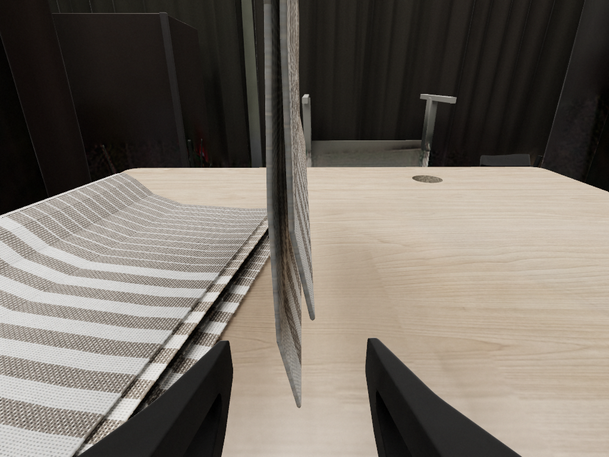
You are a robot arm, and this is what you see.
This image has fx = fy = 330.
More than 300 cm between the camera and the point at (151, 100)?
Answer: No
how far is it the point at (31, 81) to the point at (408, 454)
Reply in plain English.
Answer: Going straight from the point at (31, 81) to the point at (408, 454) covers 177 cm.
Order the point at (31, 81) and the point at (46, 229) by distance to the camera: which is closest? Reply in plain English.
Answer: Between the point at (31, 81) and the point at (46, 229), the one more in the foreground is the point at (46, 229).
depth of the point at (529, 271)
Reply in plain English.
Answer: The picture puts the point at (529, 271) at a depth of 30 cm.
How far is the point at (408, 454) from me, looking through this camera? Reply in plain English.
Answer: Along the camera's viewing axis, the point at (408, 454) is 8 cm out.
